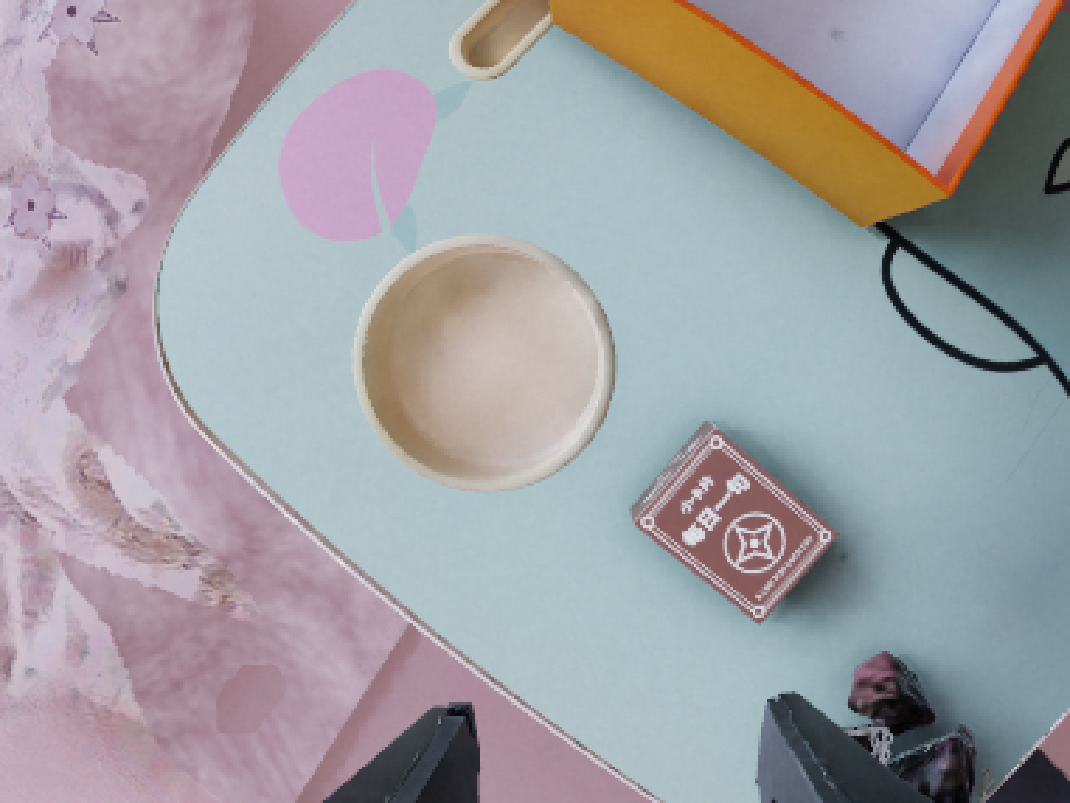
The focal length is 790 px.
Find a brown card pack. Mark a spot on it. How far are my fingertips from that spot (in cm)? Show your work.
Where the fingertips would meet: at (616, 740), depth ≈ 9.6 cm
Brown card pack: at (711, 520), depth ≈ 24.5 cm
Ahead = object depth - fingertip depth = 24.5 - 9.6 = 14.9 cm
Right of the fingertips ≈ 2.6 cm
Down from the fingertips ≈ -1.1 cm
Total distance = sqrt(ahead^2 + right^2 + down^2) = sqrt(14.9^2 + 2.6^2 + (-1.1)^2) = 15.2 cm
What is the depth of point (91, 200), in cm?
39.7
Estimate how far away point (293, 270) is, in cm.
24.9
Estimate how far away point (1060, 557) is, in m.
0.276
